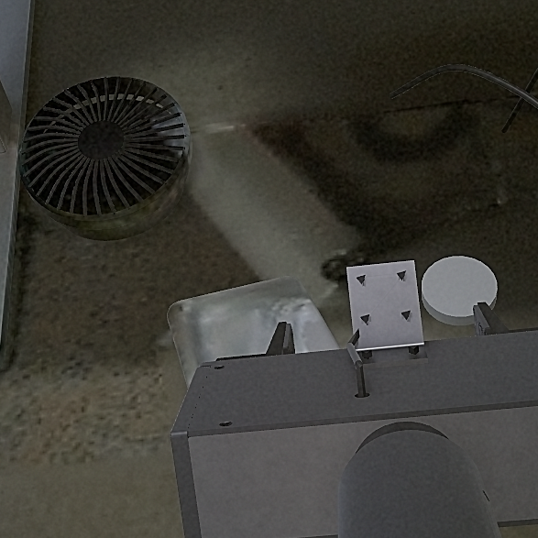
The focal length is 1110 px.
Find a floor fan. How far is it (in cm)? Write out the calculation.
Location: (86, 152)
Endpoints: (31, 197), (186, 120)
Size in pixels = √((186 - 31)² + (197 - 120)²) = 173 px
True size ≈ 20.6 cm
Depth = focal length × true size / size in pixels = 1110 × 20.6 / 173 = 132.2 cm
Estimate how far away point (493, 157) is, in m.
1.323
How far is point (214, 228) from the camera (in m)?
1.313
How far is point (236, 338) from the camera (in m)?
1.071
